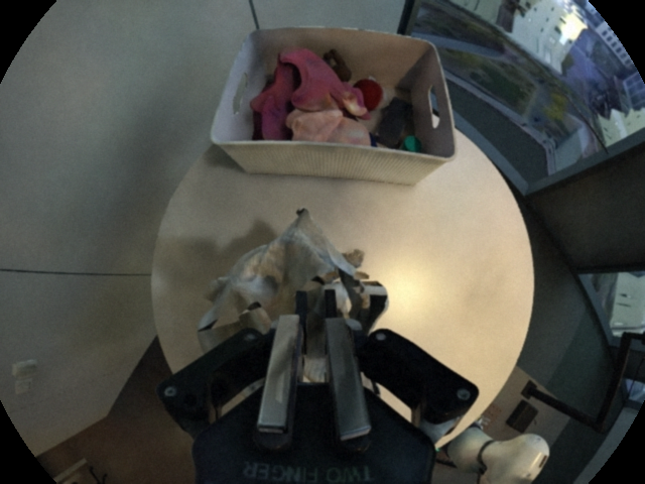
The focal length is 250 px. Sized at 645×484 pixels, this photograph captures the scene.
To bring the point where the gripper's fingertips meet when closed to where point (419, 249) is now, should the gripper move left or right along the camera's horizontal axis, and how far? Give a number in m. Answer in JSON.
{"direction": "right", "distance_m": 0.196}

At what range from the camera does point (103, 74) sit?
28.7 centimetres

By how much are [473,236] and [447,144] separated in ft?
0.739

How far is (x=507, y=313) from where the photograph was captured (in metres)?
0.443

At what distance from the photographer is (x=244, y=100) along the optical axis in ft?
1.379

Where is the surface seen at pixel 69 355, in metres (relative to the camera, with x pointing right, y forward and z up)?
(-1.211, 0.639, -0.542)

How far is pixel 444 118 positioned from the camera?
0.349 meters

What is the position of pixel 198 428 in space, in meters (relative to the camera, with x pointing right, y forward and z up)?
(-0.047, 0.066, -0.070)

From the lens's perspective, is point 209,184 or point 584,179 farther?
point 584,179

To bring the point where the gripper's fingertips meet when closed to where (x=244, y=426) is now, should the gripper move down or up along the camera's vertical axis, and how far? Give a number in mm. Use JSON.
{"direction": "down", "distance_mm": 24}

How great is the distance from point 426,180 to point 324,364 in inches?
17.28

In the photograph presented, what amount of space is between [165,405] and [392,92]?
0.653 m

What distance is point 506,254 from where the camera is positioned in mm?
459

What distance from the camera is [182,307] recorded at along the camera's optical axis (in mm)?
457

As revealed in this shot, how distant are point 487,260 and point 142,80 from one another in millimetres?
900

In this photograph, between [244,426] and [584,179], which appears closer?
[244,426]

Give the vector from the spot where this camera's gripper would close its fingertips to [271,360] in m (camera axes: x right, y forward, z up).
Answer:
(-0.016, -0.074, -0.006)

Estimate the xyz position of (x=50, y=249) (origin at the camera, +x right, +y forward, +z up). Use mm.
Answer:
(-783, 401, -22)

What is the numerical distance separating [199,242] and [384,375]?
1.539 feet

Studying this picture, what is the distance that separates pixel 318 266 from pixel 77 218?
0.758 metres

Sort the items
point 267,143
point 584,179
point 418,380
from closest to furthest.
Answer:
1. point 418,380
2. point 267,143
3. point 584,179

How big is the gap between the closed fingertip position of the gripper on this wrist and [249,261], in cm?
9.3

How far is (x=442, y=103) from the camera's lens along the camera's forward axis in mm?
351

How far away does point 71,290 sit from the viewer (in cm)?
54.5

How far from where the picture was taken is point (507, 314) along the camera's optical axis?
442mm

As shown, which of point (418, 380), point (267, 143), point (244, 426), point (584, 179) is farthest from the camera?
point (584, 179)

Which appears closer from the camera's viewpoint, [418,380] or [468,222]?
[418,380]
